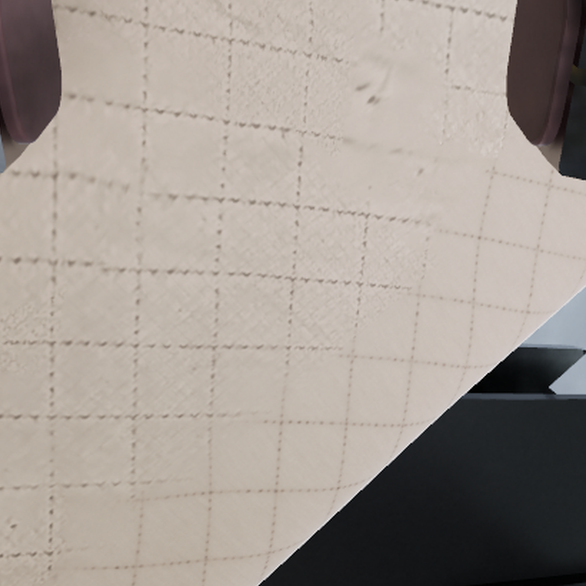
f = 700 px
How far into the scene is the point at (145, 237), counting from the camera (cm)? -> 29.8
From where this photo was taken, how far away is the point at (362, 345) (cm)? -> 35.1
Find out if the point at (96, 488) is farther than 80 cm from the camera
True or false? -> False.
